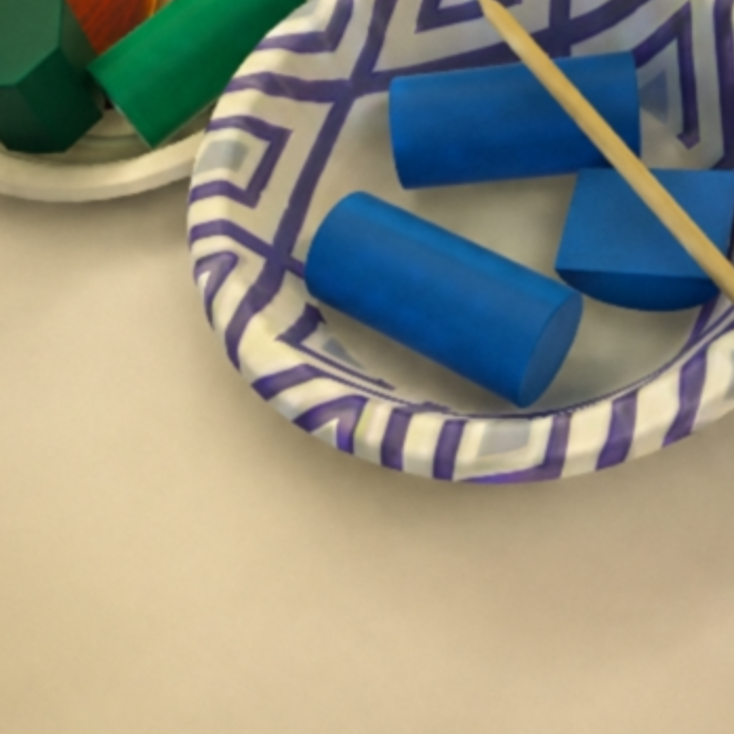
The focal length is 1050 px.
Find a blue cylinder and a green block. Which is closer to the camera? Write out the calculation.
Blue cylinder: at (457, 287), depth ≈ 23.2 cm
Green block: at (173, 47), depth ≈ 28.5 cm
Compare the depths: 23.2 < 28.5
Closer to the camera: blue cylinder
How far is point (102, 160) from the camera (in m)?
0.30
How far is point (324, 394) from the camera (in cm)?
21.9
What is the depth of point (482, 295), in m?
0.23
